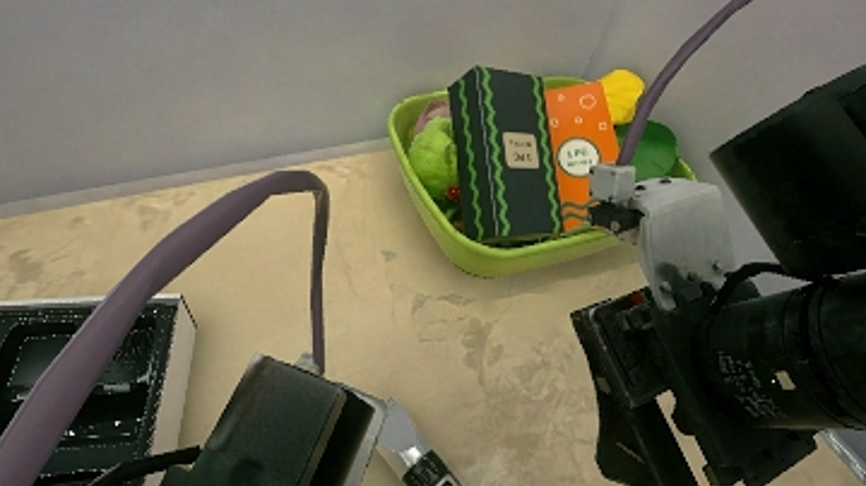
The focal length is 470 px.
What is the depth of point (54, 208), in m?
0.54
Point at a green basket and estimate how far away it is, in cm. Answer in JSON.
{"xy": [400, 131], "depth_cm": 61.9}
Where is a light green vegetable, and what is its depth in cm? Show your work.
Pixel: (424, 162)
Edges: (409, 161), (456, 154)
Size in the image = sqrt((456 - 409)**2 + (161 - 154)**2) = 48 px
Actual size ~ 5.3 cm
Depth = focal length * actual size / size in the image = 470 * 5.3 / 48 = 51.9 cm
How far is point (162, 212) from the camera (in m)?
0.55
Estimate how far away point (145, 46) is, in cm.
45.9
